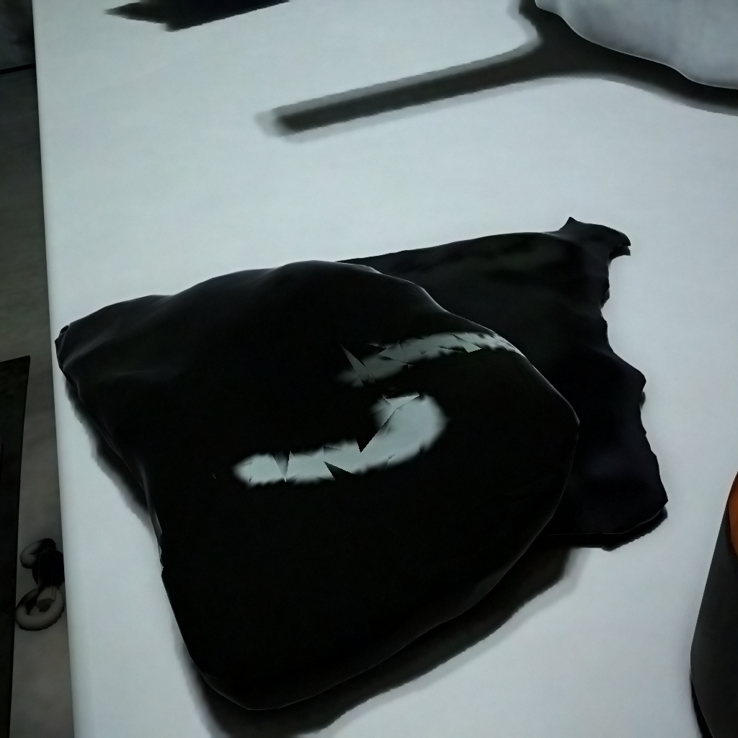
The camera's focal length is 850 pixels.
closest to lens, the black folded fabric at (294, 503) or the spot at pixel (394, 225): The black folded fabric at (294, 503).
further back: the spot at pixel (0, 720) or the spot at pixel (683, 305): The spot at pixel (0, 720).
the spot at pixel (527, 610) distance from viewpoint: 15.7 cm.
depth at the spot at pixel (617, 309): 22.6 cm.
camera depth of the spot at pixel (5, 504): 138.3 cm.
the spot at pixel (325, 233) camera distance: 26.9 cm.
